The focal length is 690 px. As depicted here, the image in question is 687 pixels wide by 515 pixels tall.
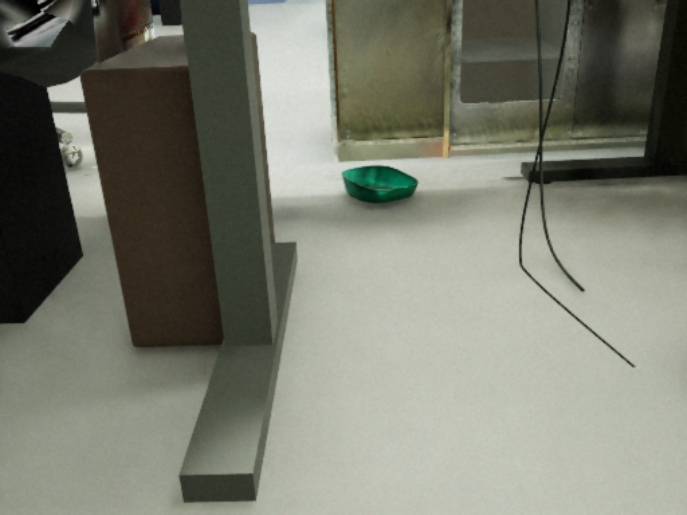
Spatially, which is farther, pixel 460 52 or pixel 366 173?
pixel 460 52

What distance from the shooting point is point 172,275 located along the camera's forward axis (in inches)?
34.50

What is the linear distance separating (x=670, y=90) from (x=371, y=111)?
0.648 meters

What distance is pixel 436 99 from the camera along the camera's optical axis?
1.634m

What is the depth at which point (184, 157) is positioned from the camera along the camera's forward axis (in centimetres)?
81.2

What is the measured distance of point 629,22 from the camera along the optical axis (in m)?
1.578

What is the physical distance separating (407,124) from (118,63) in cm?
94.6

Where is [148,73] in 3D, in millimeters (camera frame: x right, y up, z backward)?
(-220, 208, -773)

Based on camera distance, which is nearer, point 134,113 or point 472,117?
point 134,113

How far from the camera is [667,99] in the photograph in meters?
1.400

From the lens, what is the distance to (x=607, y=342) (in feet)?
2.913

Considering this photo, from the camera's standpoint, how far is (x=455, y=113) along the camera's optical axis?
1654 mm

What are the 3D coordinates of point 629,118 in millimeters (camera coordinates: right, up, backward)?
(697, 338, -1671)

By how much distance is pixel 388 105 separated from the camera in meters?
1.638

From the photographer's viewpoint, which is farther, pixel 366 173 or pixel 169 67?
pixel 366 173

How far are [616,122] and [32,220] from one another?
133.0 cm

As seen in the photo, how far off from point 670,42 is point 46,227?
1.214m
